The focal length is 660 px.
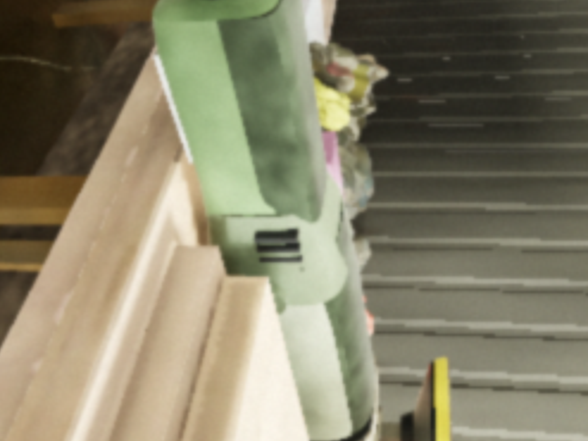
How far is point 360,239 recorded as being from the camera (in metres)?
1.549

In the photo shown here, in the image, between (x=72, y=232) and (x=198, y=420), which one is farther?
(x=72, y=232)

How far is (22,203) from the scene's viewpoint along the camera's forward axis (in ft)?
3.768

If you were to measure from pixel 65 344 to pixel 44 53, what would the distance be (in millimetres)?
1804

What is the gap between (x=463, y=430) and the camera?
138.9 centimetres

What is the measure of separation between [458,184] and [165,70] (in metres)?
1.700

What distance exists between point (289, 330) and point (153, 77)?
13.2 cm

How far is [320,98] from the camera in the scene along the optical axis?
136.0 centimetres

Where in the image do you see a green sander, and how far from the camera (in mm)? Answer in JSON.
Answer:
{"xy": [272, 215], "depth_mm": 269}

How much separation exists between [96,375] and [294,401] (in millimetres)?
129

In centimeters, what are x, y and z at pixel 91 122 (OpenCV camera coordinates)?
(-60.2, -29.3, 195.1)

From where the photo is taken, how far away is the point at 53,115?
1.885 metres

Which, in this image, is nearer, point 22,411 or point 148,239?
point 22,411

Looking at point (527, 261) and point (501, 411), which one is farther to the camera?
point (527, 261)

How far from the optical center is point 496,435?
1.376m

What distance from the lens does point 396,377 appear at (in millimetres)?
1489

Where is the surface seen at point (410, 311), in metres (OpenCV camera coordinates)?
(0.274, 0.207, 1.590)

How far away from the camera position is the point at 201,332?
23.9cm
